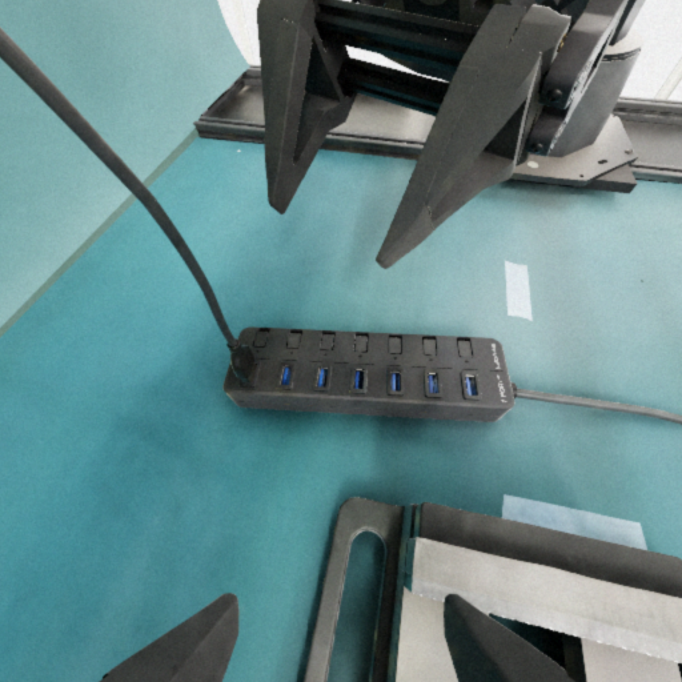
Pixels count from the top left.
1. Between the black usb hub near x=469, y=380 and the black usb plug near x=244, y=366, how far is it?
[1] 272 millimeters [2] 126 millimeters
[2]
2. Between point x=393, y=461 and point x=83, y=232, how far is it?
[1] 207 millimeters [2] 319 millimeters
[2]
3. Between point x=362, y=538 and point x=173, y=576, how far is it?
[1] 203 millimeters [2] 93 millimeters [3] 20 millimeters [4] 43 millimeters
[2]
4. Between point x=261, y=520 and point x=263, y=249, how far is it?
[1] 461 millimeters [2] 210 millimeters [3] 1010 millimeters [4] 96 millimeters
[2]
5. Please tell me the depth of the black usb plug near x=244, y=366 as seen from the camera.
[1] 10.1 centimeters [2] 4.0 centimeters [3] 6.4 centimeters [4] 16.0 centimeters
[4]
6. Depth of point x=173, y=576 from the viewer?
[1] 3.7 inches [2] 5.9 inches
[2]
